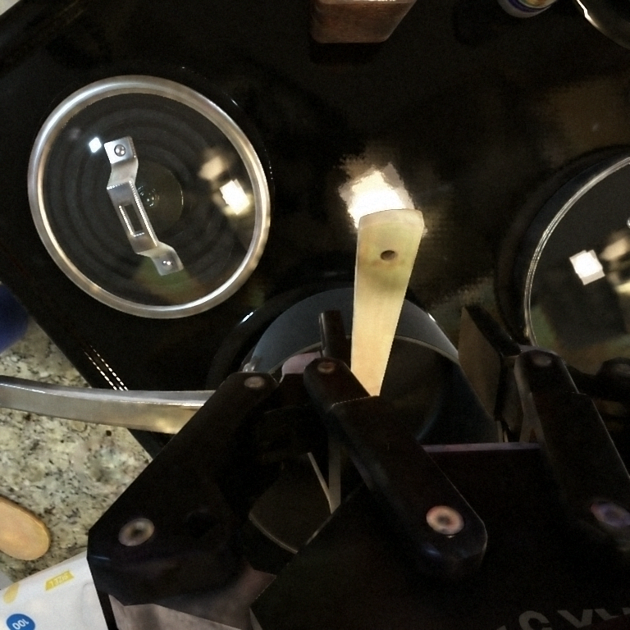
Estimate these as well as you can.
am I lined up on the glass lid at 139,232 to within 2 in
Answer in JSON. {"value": false}
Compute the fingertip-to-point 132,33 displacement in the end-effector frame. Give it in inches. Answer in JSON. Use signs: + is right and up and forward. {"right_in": -5.9, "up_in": 4.7, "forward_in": 9.5}
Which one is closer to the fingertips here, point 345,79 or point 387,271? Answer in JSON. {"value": "point 387,271"}
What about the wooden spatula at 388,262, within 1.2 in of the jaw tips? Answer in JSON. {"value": false}
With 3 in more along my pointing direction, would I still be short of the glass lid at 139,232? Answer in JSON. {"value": true}
